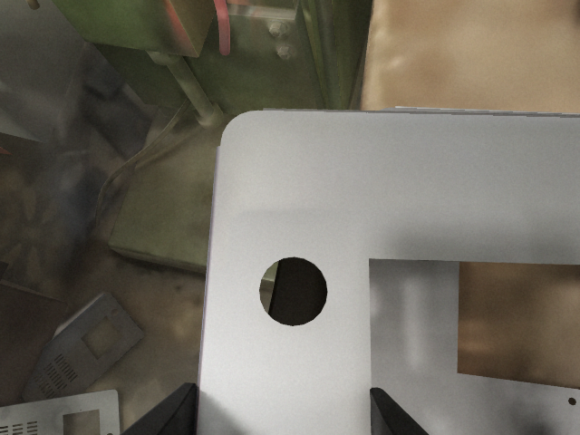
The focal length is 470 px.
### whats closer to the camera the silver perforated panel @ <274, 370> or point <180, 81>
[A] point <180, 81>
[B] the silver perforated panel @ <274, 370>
B

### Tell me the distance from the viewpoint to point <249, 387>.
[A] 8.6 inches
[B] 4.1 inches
B

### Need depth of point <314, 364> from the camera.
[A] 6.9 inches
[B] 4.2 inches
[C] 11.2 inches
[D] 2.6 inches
B

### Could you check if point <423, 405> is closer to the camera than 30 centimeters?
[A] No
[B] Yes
B

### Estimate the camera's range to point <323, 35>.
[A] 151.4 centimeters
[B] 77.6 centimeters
B

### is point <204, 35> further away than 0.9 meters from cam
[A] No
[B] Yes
A

